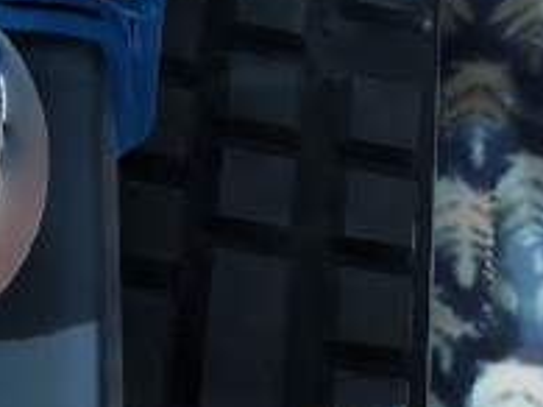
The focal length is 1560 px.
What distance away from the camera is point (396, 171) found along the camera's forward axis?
308 mm

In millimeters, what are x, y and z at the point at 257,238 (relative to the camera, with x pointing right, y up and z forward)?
(-3, -7, 294)

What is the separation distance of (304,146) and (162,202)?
3.4 cm

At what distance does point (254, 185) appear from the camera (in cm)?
29.3

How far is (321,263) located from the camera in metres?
0.30

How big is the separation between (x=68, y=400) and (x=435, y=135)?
135 mm

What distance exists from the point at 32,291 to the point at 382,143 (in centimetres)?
11.5

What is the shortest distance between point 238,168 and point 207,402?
0.04 meters

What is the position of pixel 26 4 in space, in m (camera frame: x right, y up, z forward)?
(-0.034, 0.028, 0.220)

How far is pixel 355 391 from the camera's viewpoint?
28.5 centimetres

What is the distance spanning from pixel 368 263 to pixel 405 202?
1.4 centimetres

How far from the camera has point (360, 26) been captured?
0.32m

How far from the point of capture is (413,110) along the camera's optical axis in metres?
0.31

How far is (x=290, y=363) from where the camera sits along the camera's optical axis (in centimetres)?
28.9

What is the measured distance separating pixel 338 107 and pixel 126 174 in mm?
45

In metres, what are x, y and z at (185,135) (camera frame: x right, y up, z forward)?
(-0.016, 0.013, 0.292)

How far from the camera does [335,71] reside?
0.31m

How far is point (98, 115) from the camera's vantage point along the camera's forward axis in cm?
22.0
